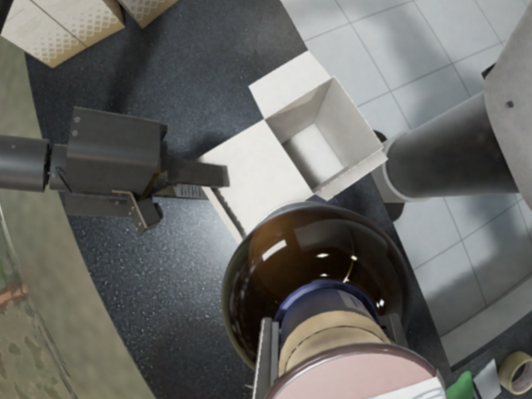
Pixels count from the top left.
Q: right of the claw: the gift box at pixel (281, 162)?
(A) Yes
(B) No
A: (B)
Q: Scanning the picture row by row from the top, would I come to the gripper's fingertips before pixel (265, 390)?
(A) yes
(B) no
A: (A)
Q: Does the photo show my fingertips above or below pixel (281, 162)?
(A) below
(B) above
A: (A)
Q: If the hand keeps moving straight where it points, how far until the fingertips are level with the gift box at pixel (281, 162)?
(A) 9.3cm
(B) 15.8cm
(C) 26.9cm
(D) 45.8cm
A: (C)
